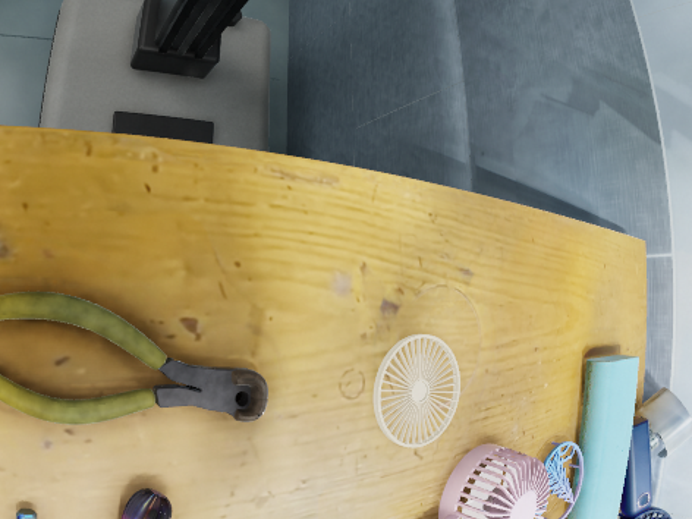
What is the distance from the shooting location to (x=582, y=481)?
1.087 ft

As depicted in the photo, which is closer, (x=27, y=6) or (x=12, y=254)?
(x=12, y=254)

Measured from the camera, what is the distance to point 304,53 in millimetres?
1166

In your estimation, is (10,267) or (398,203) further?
(398,203)

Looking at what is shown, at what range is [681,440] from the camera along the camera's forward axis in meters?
0.387

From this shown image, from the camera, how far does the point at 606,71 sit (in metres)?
0.524

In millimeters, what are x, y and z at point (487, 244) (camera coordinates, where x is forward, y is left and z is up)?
(286, -87, 10)

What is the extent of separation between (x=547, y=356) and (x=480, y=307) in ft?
0.293

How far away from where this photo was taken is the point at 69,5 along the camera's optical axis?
0.740m

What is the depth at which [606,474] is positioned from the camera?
0.334m

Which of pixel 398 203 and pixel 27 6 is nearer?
pixel 398 203

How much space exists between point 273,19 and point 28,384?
4.263 feet

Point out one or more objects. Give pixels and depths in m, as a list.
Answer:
- green handled nippers (207, 396): 0.172 m
- teal case (606, 442): 0.331 m
- brush (148, 505): 0.147 m

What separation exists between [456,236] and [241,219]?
0.427ft

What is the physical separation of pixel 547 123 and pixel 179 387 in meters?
0.600

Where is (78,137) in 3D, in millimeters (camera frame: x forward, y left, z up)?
(157, 100, 48)

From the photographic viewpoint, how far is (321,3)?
1105mm

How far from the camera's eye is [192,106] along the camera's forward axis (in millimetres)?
877
